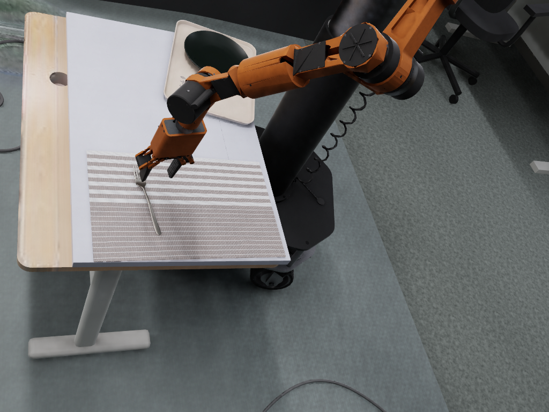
Question: Depth reading at the silver metal fork at column 156, row 228, in m? Return JSON.
Answer: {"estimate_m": 1.18}

Question: how far between the point at column 0, row 125 and the silver metal fork at column 156, row 228
Give it in m. Return JSON.
Answer: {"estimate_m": 1.08}

Question: In this image, is the point at column 370, row 172 over 4 m away from the camera? Return JSON.
Answer: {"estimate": false}

Question: Can you measure the point at column 259, row 411 to the point at column 254, row 39, in m? Return JSON.
Answer: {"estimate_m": 1.94}

Question: For this image, determine the depth of the point at column 259, row 411. Give it in m. Return JSON.
Answer: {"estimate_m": 1.67}

Question: How far away from the viewer does the point at column 54, row 288 sit, in m? Return JSON.
Answer: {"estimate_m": 1.64}

Question: Camera-to-point at column 443, row 187 range, in m? Return JSON.
Answer: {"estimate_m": 2.74}

Question: Camera-to-point at column 254, row 39 range, in m? Return JSON.
Answer: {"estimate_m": 2.84}

